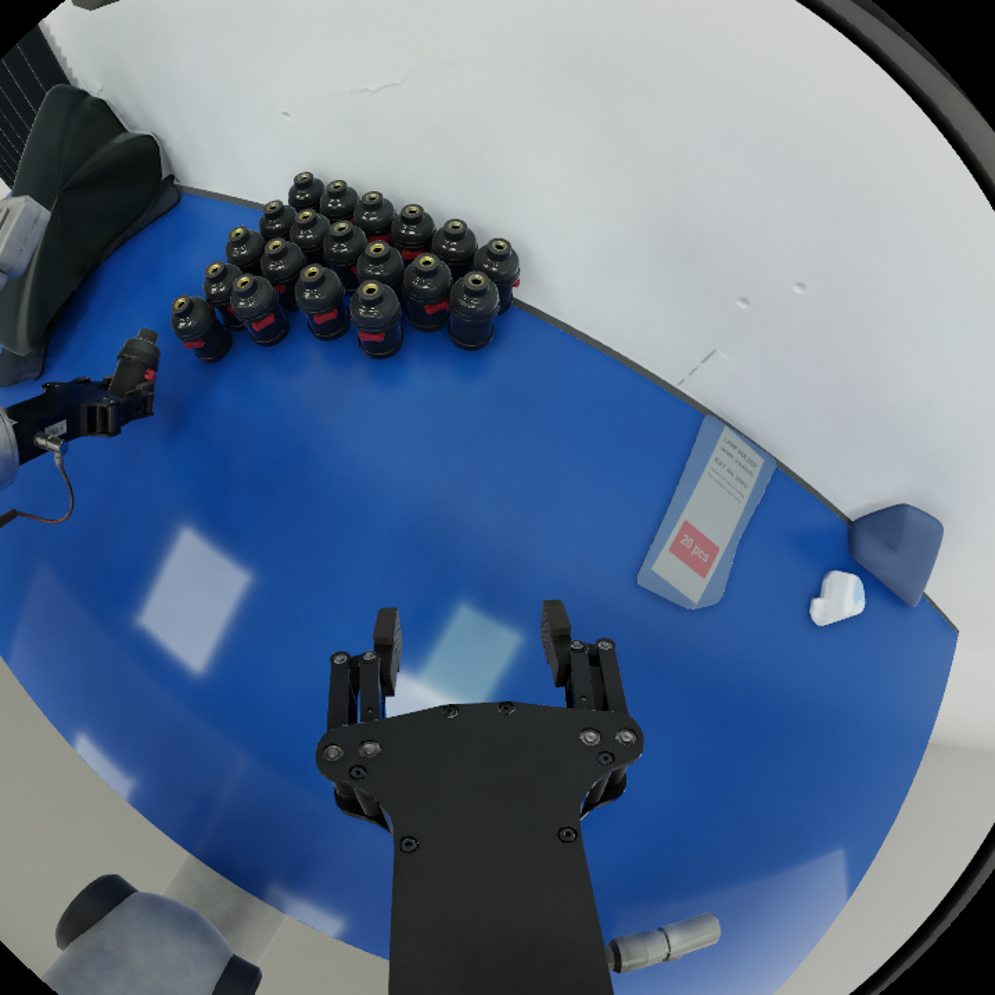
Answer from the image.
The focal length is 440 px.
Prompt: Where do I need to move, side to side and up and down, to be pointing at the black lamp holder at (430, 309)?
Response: 0.022 m to the left / 0.119 m up

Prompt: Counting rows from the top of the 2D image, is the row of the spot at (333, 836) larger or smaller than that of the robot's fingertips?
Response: Larger

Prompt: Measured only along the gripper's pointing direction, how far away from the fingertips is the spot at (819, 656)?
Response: 0.087 m

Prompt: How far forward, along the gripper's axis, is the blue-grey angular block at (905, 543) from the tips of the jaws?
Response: 0.086 m

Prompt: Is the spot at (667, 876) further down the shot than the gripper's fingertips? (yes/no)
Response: Yes

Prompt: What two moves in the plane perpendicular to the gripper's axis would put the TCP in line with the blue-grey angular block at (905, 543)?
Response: 0.429 m to the right / 0.038 m down

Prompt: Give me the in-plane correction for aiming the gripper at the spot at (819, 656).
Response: 0.357 m to the right / 0.163 m down

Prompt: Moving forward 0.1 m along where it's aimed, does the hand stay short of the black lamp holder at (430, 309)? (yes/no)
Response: Yes

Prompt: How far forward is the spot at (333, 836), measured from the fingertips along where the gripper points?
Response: 0.012 m

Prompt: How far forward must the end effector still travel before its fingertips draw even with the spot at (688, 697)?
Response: 0.080 m

